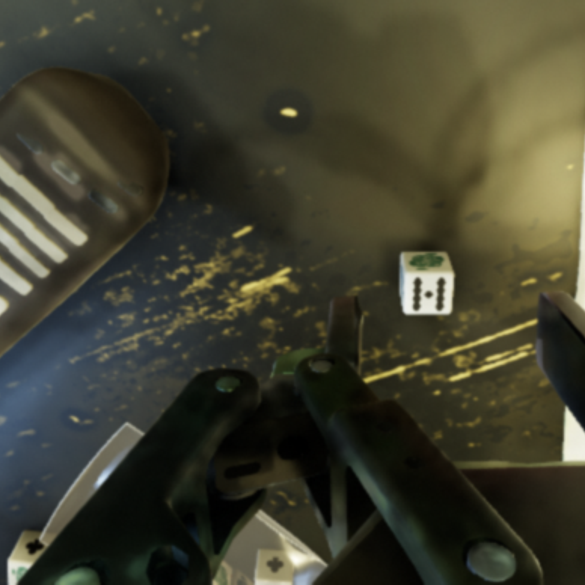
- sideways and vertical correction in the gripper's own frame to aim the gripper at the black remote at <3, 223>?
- left: 125 mm, up: 26 mm
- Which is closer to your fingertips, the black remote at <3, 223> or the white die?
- the white die
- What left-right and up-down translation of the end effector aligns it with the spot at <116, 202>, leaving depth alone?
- left: 93 mm, up: 32 mm
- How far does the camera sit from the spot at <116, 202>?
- 169 mm
